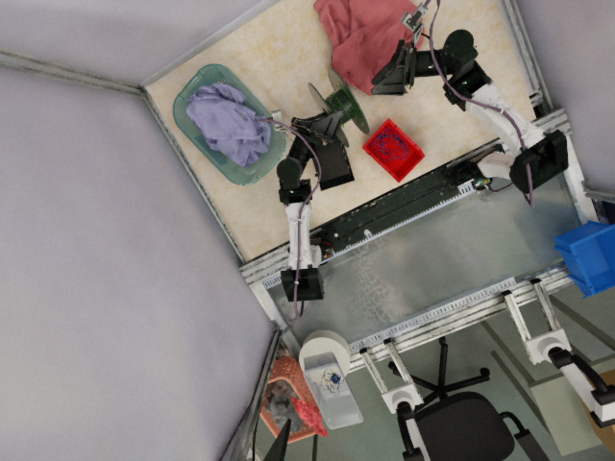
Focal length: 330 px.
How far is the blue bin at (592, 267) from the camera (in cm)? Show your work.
Real size ≈ 23.8 cm
Edges: (580, 226), (608, 287)
Size in the image = √((608 − 580)² + (287 − 226)²) = 67 px
Distance from the camera = focal length × real size ÷ size in the image = 330 × 23.8 ÷ 67 = 117.2 cm
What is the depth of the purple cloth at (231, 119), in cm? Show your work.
Real size ≈ 18.5 cm
Edges: (207, 143), (246, 106)
Size in the image = √((246 − 207)² + (143 − 106)²) = 54 px
Distance from the camera = focal length × real size ÷ size in the image = 330 × 18.5 ÷ 54 = 113.1 cm
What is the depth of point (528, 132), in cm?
68.2
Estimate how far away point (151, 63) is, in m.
1.060
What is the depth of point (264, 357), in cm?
115.6
